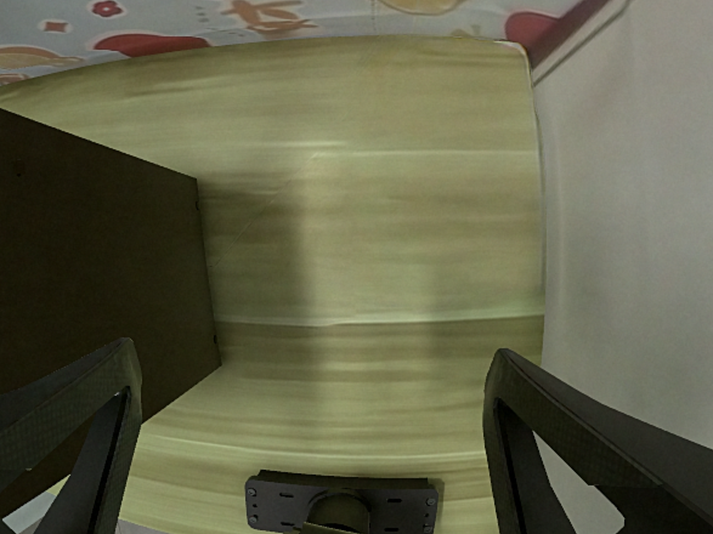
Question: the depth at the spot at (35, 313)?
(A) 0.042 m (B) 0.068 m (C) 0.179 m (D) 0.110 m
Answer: (C) 0.179 m

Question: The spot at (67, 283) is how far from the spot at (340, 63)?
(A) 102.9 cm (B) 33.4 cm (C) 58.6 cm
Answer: (B) 33.4 cm

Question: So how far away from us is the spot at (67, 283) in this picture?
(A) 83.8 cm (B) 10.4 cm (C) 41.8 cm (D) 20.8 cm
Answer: (D) 20.8 cm

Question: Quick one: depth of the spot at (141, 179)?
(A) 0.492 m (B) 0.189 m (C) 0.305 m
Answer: (C) 0.305 m

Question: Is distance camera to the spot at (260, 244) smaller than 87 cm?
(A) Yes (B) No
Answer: (A) Yes

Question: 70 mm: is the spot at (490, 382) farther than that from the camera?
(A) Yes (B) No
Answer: (A) Yes

